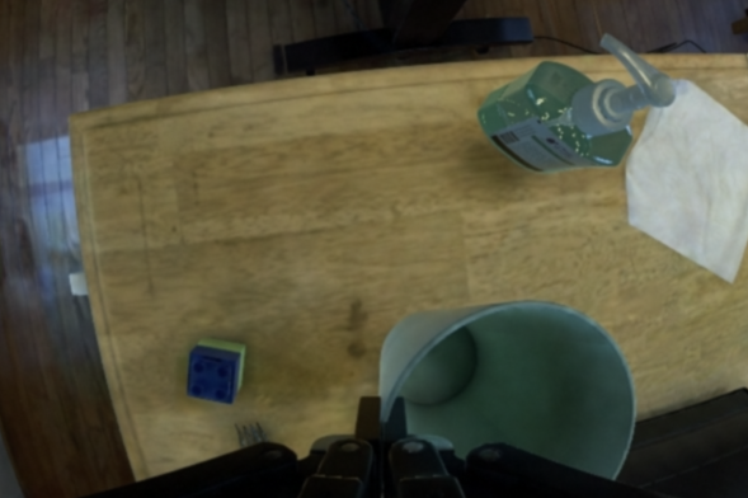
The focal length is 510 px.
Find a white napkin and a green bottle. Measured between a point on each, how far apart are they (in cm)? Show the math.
White napkin: pixel (685, 170), depth ≈ 38.2 cm
Green bottle: pixel (528, 118), depth ≈ 28.1 cm
Gap across the image ≈ 17.6 cm
Depth gap = 38.2 − 28.1 = 10.1 cm
Total distance = √(gap across the image² + depth gap²) = √(17.6² + 10.1²) = 20.3 cm
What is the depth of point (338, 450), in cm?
11.2
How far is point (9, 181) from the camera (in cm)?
115.1
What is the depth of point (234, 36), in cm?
122.9
